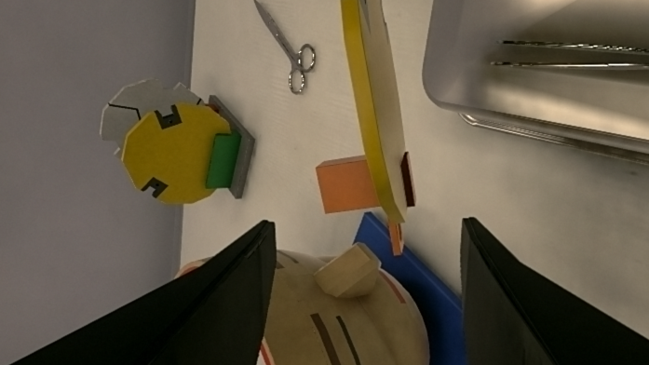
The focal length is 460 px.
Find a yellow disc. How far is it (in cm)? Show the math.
Pixel: (186, 158)
Edges: (125, 138), (209, 161)
Size in the image = √((209 - 125)² + (161 - 138)²) = 87 px
Physical size ≈ 8.9 cm
Depth = focal length · physical size / size in the image = 460 · 8.9 / 87 = 47.1 cm
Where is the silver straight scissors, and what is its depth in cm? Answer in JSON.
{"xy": [274, 27], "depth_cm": 46.9}
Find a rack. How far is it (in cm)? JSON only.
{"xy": [235, 145], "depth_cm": 52.4}
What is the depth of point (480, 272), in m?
0.10
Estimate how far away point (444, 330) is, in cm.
31.6
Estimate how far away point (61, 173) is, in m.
0.63
